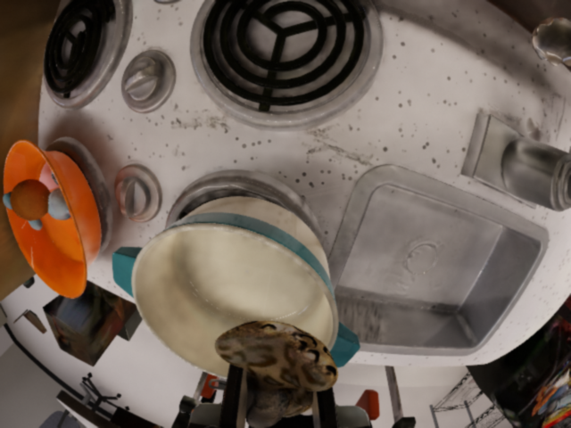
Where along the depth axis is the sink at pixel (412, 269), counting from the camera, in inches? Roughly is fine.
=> Roughly 10 in
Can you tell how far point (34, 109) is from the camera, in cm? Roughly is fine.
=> Roughly 16 cm
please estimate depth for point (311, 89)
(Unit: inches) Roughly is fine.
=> Roughly 6 in
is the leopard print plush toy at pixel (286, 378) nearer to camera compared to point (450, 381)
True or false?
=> True
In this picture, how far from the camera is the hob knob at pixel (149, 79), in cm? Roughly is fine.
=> Roughly 14 cm
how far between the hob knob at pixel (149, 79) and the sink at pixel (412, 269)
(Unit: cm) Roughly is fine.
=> Roughly 32 cm
